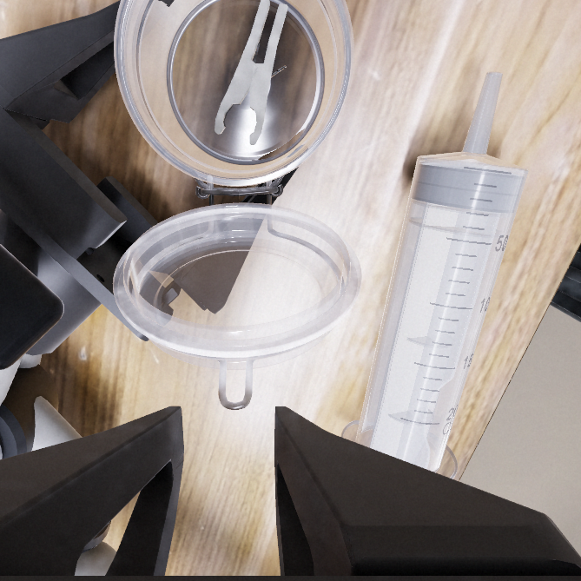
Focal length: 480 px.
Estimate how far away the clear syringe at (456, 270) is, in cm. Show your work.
Real span ~ 4.7 cm
Edge pixels: (396, 253), (495, 281)
Apparent span = sqrt((495 - 396)**2 + (281 - 253)**2) = 103 px
Depth = focal length * real span / apparent span = 480 * 4.7 / 103 = 21.9 cm
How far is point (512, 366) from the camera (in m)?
0.287
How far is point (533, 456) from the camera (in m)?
1.352
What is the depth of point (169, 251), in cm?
17.4
